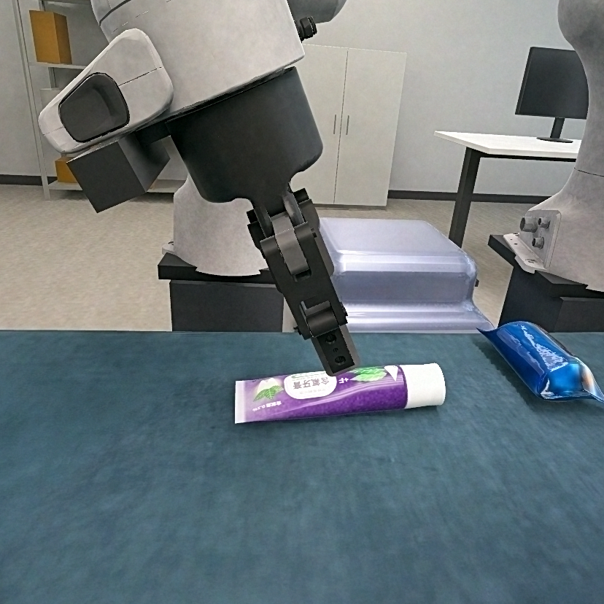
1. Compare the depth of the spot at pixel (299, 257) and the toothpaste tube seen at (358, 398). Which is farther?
The toothpaste tube seen at (358, 398).
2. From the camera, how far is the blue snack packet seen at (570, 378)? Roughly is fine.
Roughly 0.37 m.
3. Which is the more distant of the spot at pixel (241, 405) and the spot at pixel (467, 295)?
The spot at pixel (467, 295).
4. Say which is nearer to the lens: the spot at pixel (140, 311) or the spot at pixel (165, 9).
The spot at pixel (165, 9).
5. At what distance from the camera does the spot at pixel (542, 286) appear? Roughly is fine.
Roughly 0.61 m.
